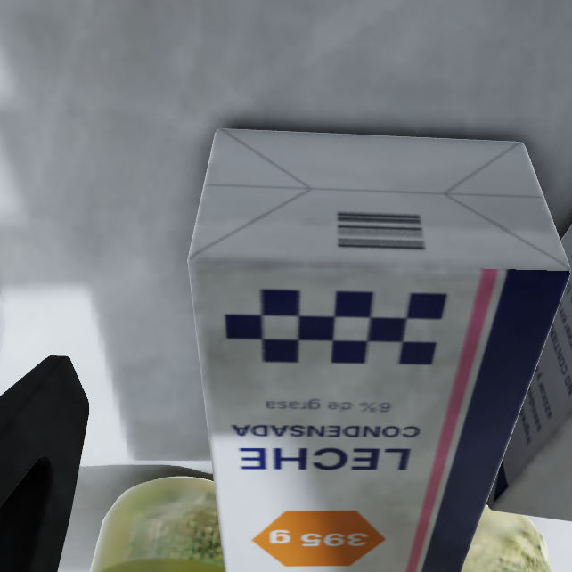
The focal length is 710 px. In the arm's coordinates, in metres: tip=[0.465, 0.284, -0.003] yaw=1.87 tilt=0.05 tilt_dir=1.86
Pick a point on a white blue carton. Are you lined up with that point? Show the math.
White blue carton: at (437, 294)
Where the gripper would land: (340, 339)
Offset right in the picture ≈ 0.016 m
Offset up in the picture ≈ 0.010 m
Picture right, in the arm's axes = (cos(yaw), sin(yaw)) = (cos(1.87), sin(1.87)) = (-0.295, 0.956)
Picture up, in the arm's axes = (-sin(yaw), cos(yaw)) = (-0.956, -0.295)
Move = offset right × picture right + offset up × picture up = 0.016 × (-0.295, 0.956) + 0.010 × (-0.956, -0.295) = (-0.014, 0.012) m
Target = tip + move = (0.465, 0.284) + (-0.014, 0.012) = (0.451, 0.296) m
Length of the move = √((-0.014)² + 0.012²) = 0.018 m
Lined up (within 0.02 m)? 0.018 < 0.02, so yes
